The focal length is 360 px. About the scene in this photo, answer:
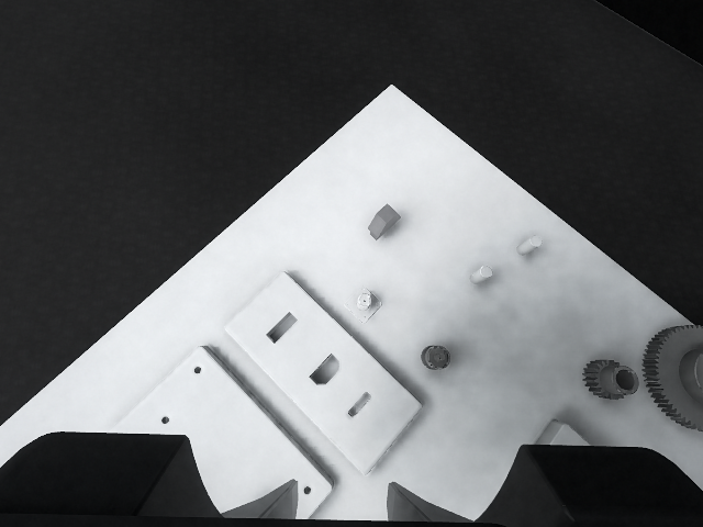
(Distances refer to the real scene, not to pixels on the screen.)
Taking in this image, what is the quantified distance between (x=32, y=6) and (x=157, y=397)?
0.334m

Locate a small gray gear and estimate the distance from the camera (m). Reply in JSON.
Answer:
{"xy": [613, 380], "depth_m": 0.201}

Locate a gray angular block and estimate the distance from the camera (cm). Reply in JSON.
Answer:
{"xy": [379, 226], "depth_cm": 22.4}

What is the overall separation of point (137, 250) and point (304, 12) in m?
0.234

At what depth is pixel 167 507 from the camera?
43mm

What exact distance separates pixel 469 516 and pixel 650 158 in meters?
0.284

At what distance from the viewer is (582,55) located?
29.7 cm

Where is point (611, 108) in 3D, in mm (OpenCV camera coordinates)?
(207, -124, 284)

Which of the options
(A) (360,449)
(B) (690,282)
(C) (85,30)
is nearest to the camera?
(A) (360,449)

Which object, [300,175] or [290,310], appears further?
[300,175]

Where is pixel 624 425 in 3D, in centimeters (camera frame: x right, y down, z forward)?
(16.4, 9.8, 21.5)

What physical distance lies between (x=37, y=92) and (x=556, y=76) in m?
0.403

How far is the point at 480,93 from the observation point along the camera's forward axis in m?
0.284

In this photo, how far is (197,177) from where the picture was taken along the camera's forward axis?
25.8 centimetres

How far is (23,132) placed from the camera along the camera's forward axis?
264 millimetres

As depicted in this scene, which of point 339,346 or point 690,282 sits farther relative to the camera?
point 690,282

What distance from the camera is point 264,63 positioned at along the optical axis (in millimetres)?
286

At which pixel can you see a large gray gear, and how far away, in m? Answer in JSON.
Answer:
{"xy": [681, 365], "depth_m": 0.214}

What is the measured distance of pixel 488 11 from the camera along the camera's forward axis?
30.7 cm

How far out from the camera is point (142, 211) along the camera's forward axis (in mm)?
249
